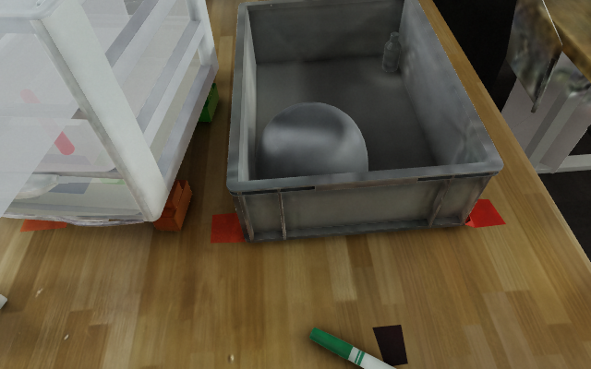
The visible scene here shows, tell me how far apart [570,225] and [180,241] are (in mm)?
1407

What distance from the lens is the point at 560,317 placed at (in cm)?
42.2

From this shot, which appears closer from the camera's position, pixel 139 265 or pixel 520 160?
pixel 139 265

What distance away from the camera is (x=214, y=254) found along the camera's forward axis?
488mm

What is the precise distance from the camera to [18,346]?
42.5 centimetres

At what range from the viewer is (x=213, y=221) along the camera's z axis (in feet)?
1.699

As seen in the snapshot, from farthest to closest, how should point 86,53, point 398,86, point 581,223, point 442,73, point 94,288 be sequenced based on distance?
1. point 581,223
2. point 398,86
3. point 442,73
4. point 94,288
5. point 86,53

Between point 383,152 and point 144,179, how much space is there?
337 millimetres

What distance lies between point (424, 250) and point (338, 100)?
299 millimetres

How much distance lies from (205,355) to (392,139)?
0.394 metres

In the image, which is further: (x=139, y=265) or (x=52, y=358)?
(x=139, y=265)

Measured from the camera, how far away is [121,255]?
0.491 m

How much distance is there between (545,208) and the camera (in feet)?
1.675

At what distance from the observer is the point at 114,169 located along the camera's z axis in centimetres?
39.5

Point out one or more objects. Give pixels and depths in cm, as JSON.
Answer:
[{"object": "orange block", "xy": [180, 205], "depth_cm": 50.6}, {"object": "small bottle", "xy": [394, 57], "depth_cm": 66.7}]

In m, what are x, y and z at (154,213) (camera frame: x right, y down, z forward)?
(-0.163, 0.034, 0.449)

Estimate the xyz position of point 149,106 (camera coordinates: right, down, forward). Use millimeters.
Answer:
(-164, -87, 435)

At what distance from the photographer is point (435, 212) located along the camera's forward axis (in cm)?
46.5
